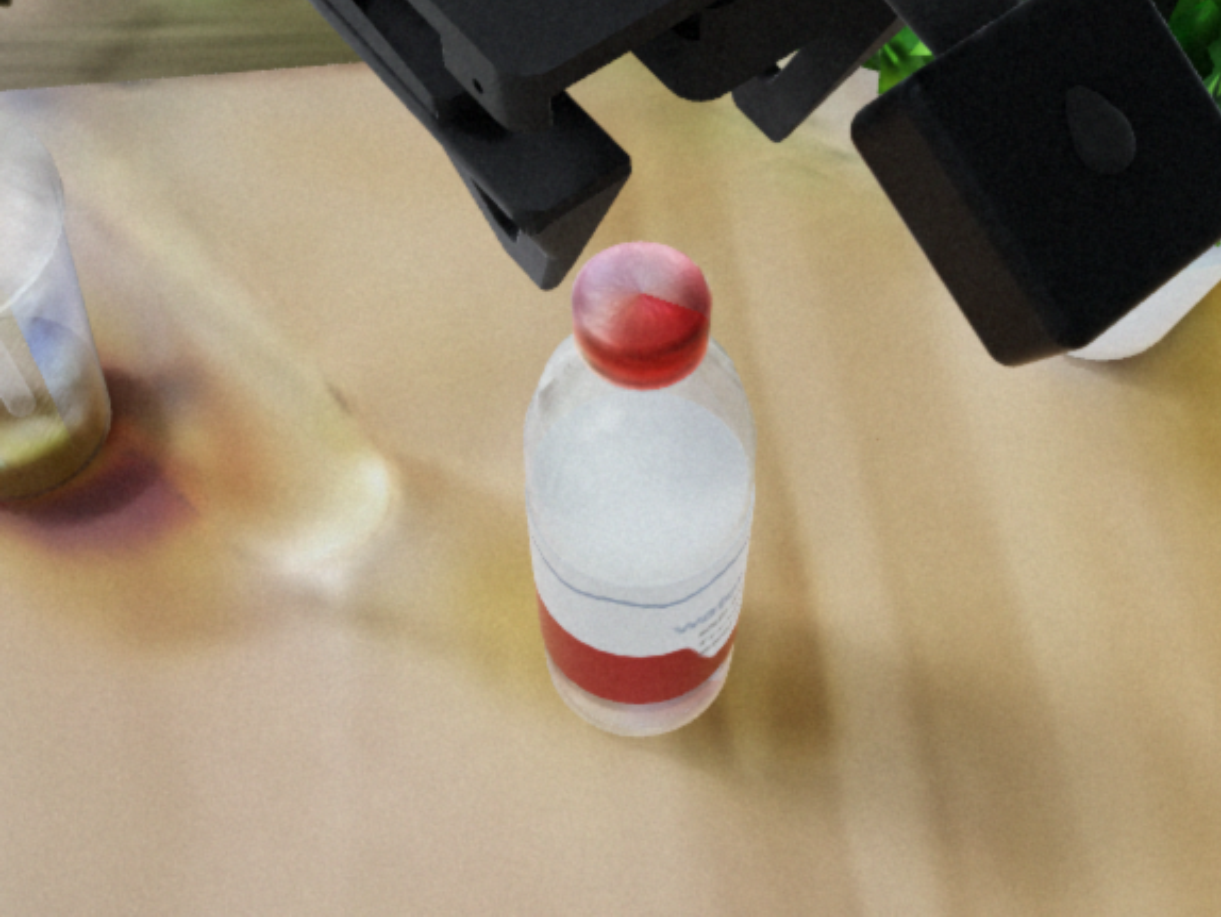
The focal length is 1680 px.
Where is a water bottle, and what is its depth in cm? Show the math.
Pixel: (666, 530)
Edge pixels: (530, 534), (750, 537)
Apparent span = sqrt((750 - 530)^2 + (537 - 534)^2) = 220 px
Real span: about 6.0 cm
Distance = focal length * real span / apparent span = 1680 * 6.0 / 220 = 45.8 cm
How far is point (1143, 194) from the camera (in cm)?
22.1
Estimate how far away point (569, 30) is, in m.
0.235
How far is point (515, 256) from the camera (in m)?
0.328
